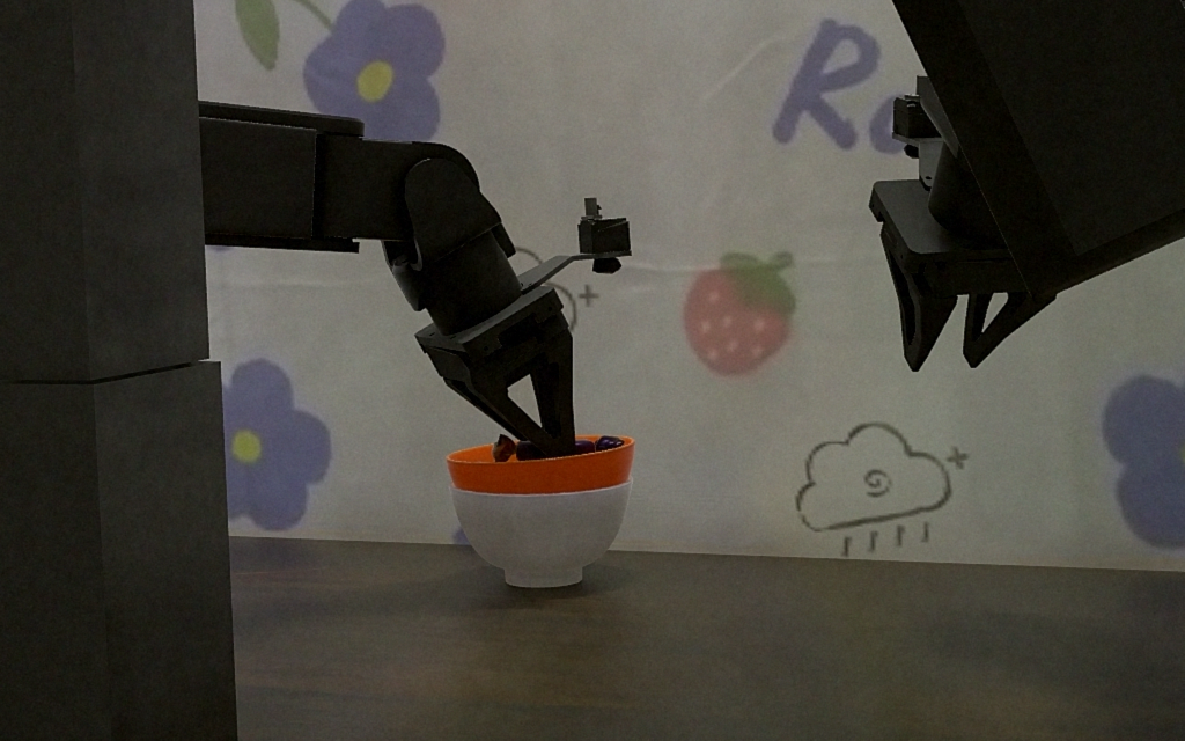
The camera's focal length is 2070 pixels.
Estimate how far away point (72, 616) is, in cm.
63.2
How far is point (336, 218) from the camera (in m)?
1.17
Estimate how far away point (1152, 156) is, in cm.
68.1
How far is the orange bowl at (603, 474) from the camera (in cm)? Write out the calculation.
Real size ≈ 11.1 cm
Opposite edges: (450, 473), (632, 461)
Size in the image = √((632 - 450)² + (473 - 461)²) = 182 px
Depth = focal length × real size / size in the image = 2070 × 11.1 / 182 = 126.2 cm
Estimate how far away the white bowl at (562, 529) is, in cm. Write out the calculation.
Real size ≈ 9.4 cm
Opposite edges: (465, 535), (618, 530)
Size in the image = √((618 - 465)² + (535 - 530)²) = 153 px
Depth = focal length × real size / size in the image = 2070 × 9.4 / 153 = 127.2 cm
